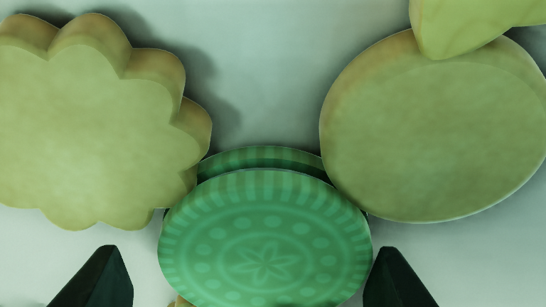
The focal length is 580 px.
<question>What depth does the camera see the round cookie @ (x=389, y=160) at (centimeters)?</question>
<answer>9.4 centimeters.</answer>
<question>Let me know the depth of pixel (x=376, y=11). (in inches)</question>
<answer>3.4 inches.</answer>
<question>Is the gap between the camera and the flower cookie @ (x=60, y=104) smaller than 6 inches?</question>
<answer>Yes.</answer>
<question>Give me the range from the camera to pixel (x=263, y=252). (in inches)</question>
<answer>The camera is 4.2 inches from pixel (x=263, y=252).</answer>
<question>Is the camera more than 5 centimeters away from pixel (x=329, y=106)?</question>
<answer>Yes.</answer>
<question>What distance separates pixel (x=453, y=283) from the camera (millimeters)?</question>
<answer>The camera is 130 millimeters from pixel (x=453, y=283).</answer>
